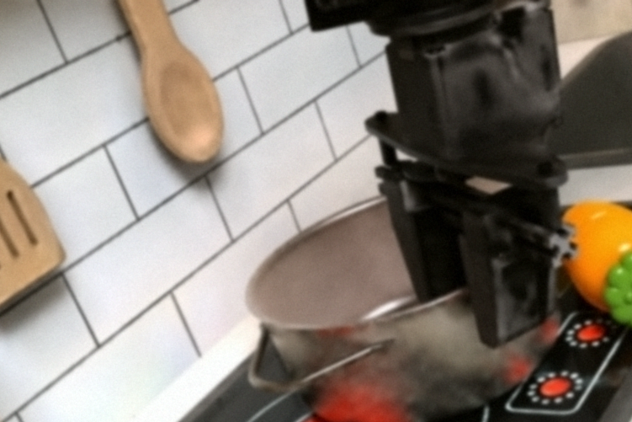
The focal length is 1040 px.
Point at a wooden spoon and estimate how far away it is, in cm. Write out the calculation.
Position in the image: (186, 94)
Opposite edges: (141, 86), (205, 68)
Size in the image = sqrt((205 - 141)^2 + (86 - 68)^2) = 66 px
Real size ≈ 3.1 cm
Depth = focal length * real size / size in the image = 1040 * 3.1 / 66 = 48.8 cm
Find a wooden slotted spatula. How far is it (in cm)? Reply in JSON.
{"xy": [10, 254], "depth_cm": 39.8}
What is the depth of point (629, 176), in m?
0.536
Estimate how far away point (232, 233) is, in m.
0.526
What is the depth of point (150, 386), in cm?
48.1
